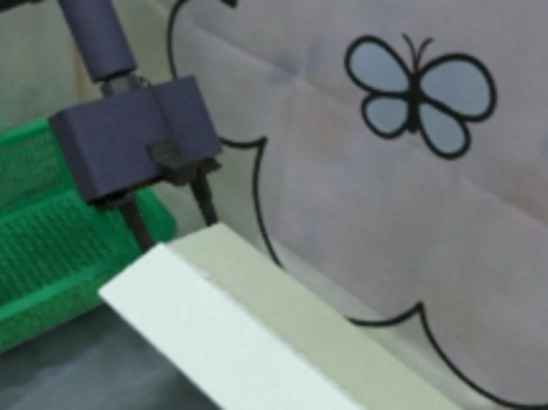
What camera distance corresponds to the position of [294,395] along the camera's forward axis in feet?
1.932

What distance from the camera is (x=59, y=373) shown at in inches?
33.15

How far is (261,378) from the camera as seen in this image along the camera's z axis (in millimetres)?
602

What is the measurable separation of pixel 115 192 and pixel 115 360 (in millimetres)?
241

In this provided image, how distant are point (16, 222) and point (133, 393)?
305 millimetres

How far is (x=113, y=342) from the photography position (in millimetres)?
873

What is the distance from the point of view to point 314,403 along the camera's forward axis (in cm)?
58.3

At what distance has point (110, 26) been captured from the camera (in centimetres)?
71.9

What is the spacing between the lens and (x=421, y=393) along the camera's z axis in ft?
1.995

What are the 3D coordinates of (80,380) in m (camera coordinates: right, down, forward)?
(-0.217, 0.200, 0.836)

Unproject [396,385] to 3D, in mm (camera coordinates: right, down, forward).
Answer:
(106, 156, 610)

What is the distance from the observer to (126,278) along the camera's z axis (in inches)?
26.77

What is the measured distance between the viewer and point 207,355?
621 mm

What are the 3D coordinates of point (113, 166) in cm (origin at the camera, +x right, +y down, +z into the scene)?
(-14.5, -3.3, 69.6)
